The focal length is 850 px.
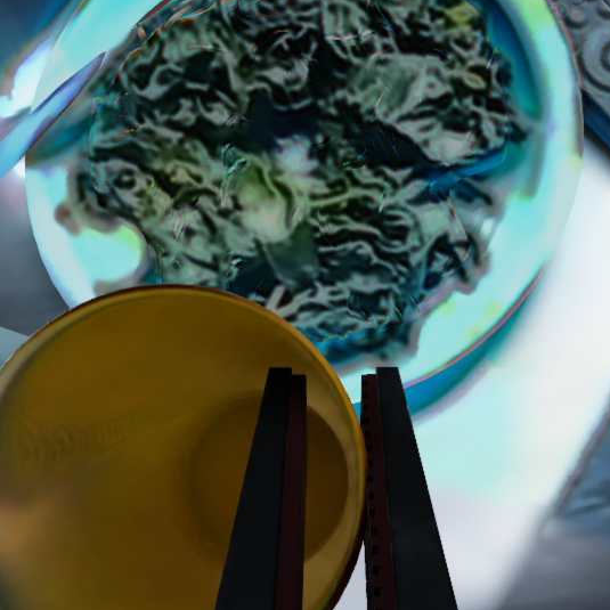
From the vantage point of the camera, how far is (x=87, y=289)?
14.11 inches

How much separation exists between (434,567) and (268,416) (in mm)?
46

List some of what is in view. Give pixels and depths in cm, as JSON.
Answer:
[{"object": "utensil", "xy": [22, 140], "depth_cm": 37.2}]

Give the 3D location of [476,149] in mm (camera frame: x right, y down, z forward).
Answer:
(71, -64, 347)

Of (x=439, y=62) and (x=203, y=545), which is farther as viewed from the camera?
(x=439, y=62)

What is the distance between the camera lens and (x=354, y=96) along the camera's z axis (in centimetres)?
34.9

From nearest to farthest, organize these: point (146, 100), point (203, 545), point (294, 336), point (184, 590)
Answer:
point (294, 336) < point (184, 590) < point (203, 545) < point (146, 100)

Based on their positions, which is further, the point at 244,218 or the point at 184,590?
the point at 244,218

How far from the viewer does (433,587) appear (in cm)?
12.3

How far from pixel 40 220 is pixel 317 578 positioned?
0.229 metres

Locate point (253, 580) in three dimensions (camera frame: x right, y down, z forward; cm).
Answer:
(-0.8, 4.1, 12.5)

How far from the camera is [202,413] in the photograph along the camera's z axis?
25.3cm

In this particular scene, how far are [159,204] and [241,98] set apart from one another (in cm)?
5.7

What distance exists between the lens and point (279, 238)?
1.110ft

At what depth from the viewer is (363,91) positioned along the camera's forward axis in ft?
1.142

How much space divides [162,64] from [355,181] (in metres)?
0.103

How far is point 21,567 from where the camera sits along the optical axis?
0.165m

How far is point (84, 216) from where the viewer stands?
368 mm
